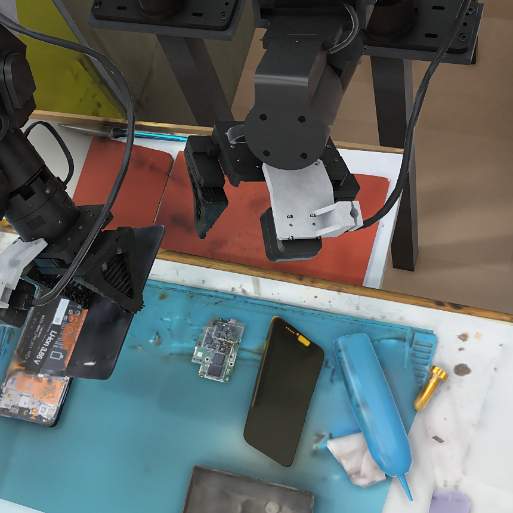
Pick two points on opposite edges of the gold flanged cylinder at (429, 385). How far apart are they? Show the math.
Physical size ≈ 4.5 cm
Opposite edges: (415, 408), (441, 368)
Apparent size = sqrt((441 - 415)^2 + (408 - 368)^2) = 48 px
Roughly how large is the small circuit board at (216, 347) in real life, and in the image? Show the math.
Physical size ≈ 6.4 cm
Opposite edges: (207, 378), (224, 320)
Apparent size = sqrt((224 - 207)^2 + (378 - 320)^2) = 60 px
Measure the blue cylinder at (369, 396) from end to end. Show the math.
Physical size ≈ 15.3 cm
Opposite edges: (347, 335), (404, 490)
Apparent size = sqrt((404 - 347)^2 + (490 - 335)^2) = 165 px
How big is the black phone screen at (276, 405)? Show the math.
Physical size ≈ 12.8 cm
Opposite edges: (262, 453), (300, 332)
Apparent size = sqrt((300 - 262)^2 + (453 - 332)^2) = 127 px
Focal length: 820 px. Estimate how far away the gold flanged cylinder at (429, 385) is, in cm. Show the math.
Depth = focal length * physical size / apparent size = 820 * 4.5 / 48 = 76.9 cm
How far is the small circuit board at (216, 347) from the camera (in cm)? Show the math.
Depth = focal length * physical size / apparent size = 820 * 6.4 / 60 = 87.5 cm
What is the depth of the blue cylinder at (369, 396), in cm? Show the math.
Depth = focal length * physical size / apparent size = 820 * 15.3 / 165 = 76.0 cm
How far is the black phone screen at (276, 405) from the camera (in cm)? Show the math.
Depth = focal length * physical size / apparent size = 820 * 12.8 / 127 = 82.6 cm
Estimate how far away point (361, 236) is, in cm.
91.3
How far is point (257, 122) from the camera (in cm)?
55.0
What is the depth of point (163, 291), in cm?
90.0
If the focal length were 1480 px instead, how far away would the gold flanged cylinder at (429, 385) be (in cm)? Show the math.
Depth = focal length * physical size / apparent size = 1480 * 4.5 / 48 = 138.8 cm
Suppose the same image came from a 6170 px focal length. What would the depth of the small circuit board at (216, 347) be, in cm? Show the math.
Depth = focal length * physical size / apparent size = 6170 * 6.4 / 60 = 658.1 cm
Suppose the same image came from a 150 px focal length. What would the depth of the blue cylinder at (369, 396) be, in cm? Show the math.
Depth = focal length * physical size / apparent size = 150 * 15.3 / 165 = 13.9 cm
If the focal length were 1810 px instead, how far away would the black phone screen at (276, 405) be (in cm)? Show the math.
Depth = focal length * physical size / apparent size = 1810 * 12.8 / 127 = 182.4 cm
